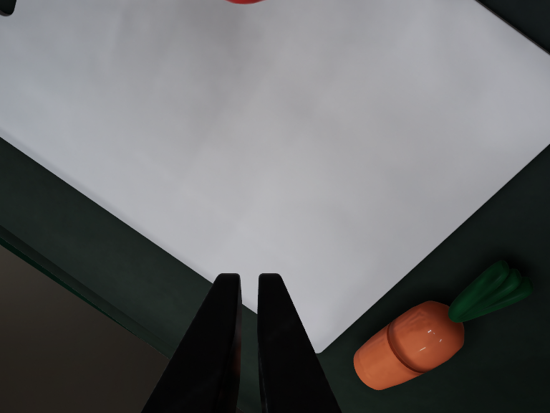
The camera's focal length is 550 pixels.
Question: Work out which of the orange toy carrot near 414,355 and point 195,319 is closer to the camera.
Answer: Point 195,319

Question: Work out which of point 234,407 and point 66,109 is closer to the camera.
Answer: Point 234,407

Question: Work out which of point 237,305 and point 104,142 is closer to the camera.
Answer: Point 237,305

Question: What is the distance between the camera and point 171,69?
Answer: About 35.8 centimeters

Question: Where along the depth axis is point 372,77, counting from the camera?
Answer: About 31.9 centimeters

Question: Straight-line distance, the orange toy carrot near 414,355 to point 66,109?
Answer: About 30.1 centimeters

